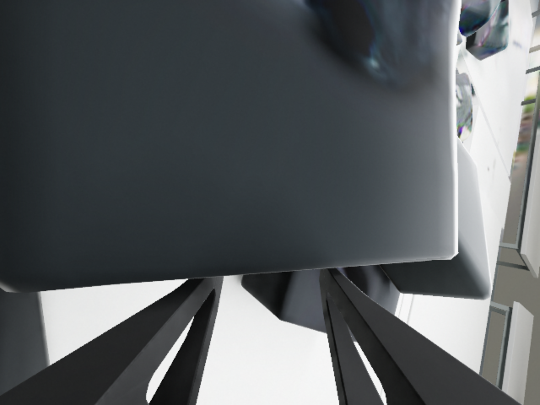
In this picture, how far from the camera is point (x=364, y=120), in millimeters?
The depth is 77 mm.

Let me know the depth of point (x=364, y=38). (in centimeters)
8 cm or so.

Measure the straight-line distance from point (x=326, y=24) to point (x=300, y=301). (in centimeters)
It comes to 24 cm.

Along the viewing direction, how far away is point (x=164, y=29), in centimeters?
Estimated at 5 cm.

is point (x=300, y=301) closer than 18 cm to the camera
no

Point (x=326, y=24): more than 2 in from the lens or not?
yes

